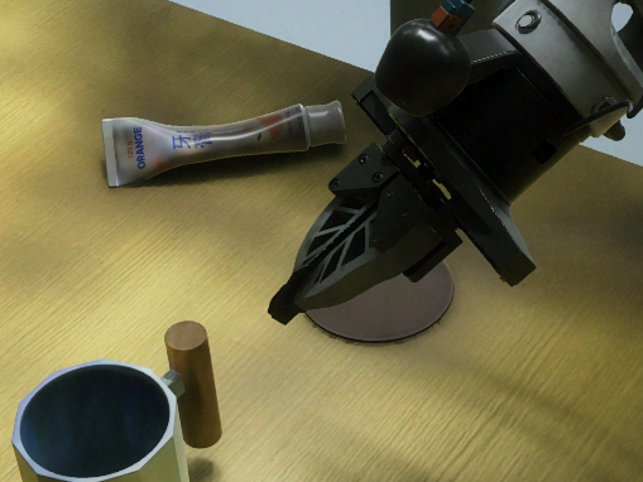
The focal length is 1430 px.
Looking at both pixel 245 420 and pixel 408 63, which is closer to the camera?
pixel 408 63

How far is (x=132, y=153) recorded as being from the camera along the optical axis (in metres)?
1.016

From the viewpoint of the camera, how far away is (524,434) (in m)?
0.827

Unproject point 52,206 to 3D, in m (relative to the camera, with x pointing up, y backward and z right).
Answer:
(0.024, -1.000, -0.188)

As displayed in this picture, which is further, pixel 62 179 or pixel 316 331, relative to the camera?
pixel 62 179

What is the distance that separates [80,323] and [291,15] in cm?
169.1

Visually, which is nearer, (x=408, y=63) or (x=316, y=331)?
(x=408, y=63)

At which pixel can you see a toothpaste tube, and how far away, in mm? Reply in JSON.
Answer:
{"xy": [273, 133], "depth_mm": 1008}

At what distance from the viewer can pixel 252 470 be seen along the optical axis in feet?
2.675

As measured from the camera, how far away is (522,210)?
0.976 metres

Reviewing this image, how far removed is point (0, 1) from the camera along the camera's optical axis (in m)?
1.208

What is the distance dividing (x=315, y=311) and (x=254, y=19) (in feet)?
5.541

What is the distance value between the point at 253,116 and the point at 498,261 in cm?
46.2

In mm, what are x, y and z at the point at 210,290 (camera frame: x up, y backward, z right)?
(-32, -929, -72)

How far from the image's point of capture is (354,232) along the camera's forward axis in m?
0.687

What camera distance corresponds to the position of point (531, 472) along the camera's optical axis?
80.6 cm

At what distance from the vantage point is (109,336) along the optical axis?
90.1cm

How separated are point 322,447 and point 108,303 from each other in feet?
0.614
